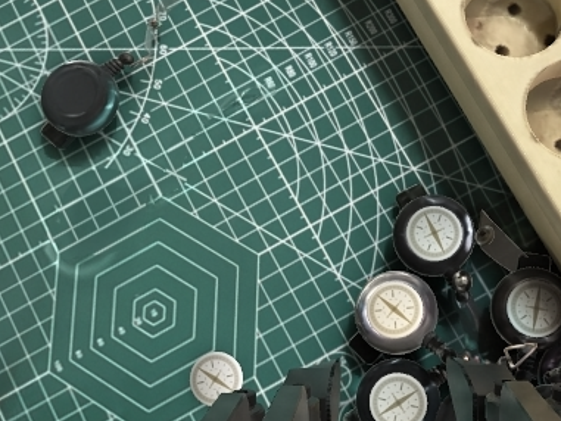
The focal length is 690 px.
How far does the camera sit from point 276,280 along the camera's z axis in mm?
291

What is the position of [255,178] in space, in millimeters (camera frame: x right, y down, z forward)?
(-10, -13, 301)

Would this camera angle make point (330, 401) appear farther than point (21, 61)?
No

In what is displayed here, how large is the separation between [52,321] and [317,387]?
0.162 meters

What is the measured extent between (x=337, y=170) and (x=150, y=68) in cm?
9.6

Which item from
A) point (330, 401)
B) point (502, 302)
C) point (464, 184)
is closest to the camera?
point (330, 401)

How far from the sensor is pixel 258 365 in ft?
0.936

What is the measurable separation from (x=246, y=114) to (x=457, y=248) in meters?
0.109

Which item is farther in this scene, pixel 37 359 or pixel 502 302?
pixel 37 359

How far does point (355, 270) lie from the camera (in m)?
0.287

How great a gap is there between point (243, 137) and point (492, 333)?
0.134 meters

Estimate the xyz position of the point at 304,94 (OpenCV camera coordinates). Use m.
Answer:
(0.011, -0.050, 0.305)

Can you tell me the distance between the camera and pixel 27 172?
316 mm

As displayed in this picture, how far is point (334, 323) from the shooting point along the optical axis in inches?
11.17

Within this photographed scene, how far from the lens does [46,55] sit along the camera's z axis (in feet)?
1.069

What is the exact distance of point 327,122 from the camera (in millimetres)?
301

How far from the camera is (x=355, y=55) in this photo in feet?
1.001
